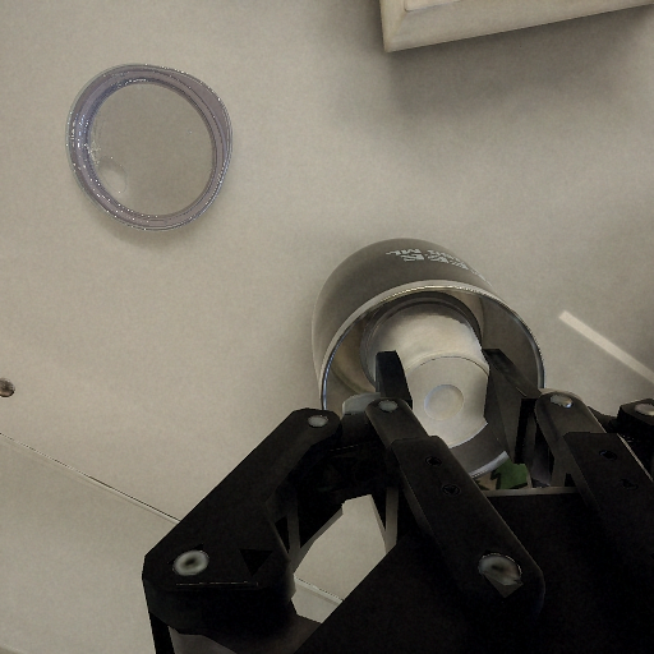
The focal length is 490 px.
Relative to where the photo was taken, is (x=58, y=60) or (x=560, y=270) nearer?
(x=58, y=60)

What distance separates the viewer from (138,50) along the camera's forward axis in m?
0.240

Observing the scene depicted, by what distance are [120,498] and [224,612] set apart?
285mm

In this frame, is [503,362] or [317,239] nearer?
[503,362]

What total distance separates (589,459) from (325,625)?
2.29 inches

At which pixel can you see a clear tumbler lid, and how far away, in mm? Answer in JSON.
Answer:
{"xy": [124, 113], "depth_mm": 241}

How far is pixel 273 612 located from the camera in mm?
75

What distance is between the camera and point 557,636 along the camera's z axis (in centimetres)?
6.7

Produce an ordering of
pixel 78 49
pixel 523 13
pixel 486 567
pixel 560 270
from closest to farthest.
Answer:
1. pixel 486 567
2. pixel 523 13
3. pixel 78 49
4. pixel 560 270

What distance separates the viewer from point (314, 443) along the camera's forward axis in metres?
0.109

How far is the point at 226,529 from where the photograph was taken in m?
0.084

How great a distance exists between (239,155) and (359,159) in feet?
0.208

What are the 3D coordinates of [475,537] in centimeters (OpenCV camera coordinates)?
(2.3, 3.2, 7.5)

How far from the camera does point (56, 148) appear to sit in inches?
10.02

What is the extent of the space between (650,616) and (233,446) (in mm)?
265

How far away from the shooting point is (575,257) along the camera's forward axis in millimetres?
273

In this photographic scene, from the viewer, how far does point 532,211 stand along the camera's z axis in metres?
0.265

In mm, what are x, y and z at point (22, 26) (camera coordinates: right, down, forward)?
(-149, -147, 237)
